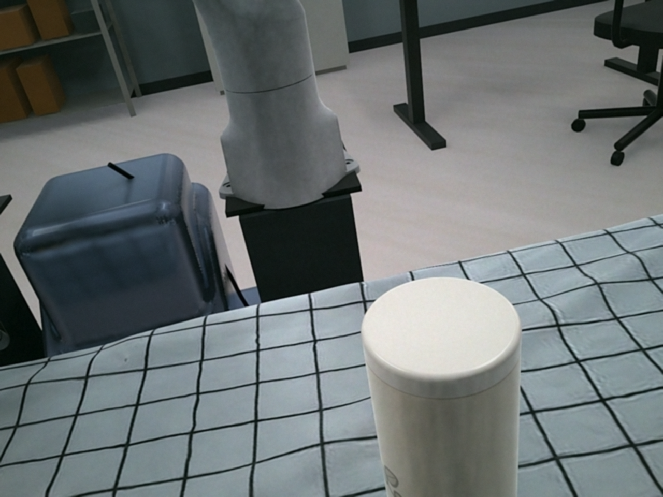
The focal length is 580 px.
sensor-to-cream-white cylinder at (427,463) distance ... 9.2 inches
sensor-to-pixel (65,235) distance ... 27.4 inches
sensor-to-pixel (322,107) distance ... 27.9 inches
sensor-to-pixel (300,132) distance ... 26.8 inches
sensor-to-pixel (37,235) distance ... 27.4 inches
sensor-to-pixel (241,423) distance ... 16.8 inches
